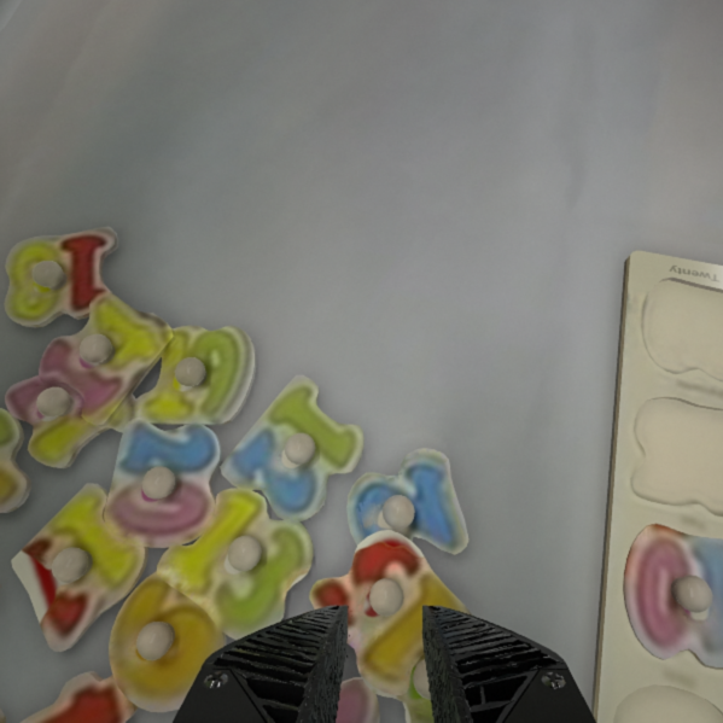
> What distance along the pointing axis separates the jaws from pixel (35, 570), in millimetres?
roughly 32 mm
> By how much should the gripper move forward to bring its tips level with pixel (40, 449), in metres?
roughly 0.044 m
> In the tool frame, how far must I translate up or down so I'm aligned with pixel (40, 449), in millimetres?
up: 44 mm
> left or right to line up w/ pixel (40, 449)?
left
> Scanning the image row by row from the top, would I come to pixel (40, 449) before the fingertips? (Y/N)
Y
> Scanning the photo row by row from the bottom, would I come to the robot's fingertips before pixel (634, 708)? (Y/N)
N
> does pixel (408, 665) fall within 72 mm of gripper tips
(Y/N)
Y
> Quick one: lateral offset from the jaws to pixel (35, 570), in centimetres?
left: 12.7 cm
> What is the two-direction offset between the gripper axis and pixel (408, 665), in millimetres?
right: 8 mm, down: 25 mm
